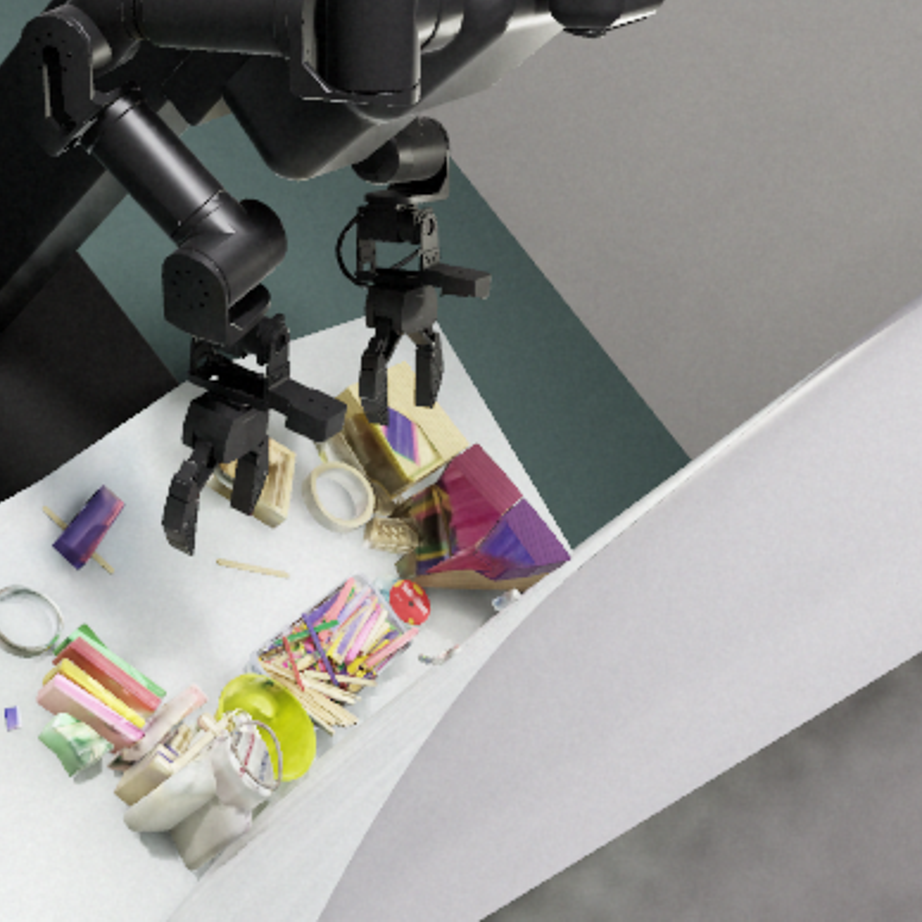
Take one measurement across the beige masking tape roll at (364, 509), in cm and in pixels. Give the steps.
True span ~ 9.3 cm
Edges: (311, 470), (363, 522)
Apparent span = sqrt((363 - 311)**2 + (522 - 470)**2) = 74 px
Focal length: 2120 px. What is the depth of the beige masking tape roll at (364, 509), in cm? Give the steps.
Depth = focal length * true span / apparent span = 2120 * 9.3 / 74 = 266.4 cm
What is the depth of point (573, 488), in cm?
389.6
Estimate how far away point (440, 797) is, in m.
1.72
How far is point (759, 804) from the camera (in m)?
2.01
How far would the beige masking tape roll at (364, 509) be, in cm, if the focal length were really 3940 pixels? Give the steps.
Depth = focal length * true span / apparent span = 3940 * 9.3 / 74 = 495.2 cm
